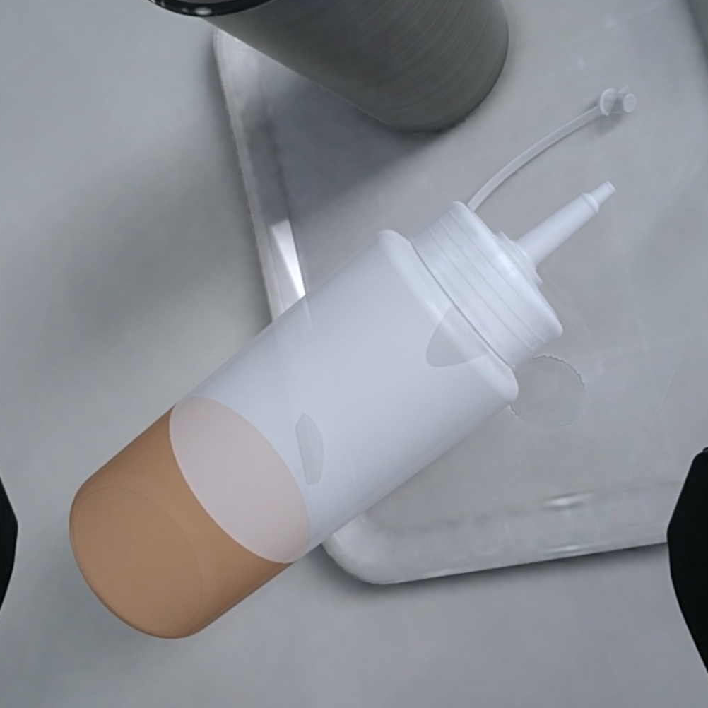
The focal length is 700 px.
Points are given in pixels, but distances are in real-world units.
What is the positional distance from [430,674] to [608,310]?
0.147 metres

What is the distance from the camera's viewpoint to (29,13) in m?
0.375

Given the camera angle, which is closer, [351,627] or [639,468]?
[639,468]

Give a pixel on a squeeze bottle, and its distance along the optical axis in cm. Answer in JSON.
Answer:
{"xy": [327, 446], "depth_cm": 20.4}

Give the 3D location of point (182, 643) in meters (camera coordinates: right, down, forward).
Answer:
(-0.076, 0.128, 0.312)

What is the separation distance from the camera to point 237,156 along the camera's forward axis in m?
0.295

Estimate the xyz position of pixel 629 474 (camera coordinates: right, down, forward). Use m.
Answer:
(0.090, 0.039, 0.229)

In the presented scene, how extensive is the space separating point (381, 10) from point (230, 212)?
0.151 metres

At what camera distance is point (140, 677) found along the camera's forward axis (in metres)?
0.321

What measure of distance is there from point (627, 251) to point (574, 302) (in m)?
0.023

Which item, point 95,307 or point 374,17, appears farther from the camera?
point 95,307

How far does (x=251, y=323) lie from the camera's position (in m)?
0.303

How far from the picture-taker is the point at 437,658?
0.260m

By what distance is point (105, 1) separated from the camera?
1.148ft

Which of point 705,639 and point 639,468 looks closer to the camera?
point 705,639

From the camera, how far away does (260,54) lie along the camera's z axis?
0.990ft

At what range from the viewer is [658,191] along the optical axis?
0.229 meters

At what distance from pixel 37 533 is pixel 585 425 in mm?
274
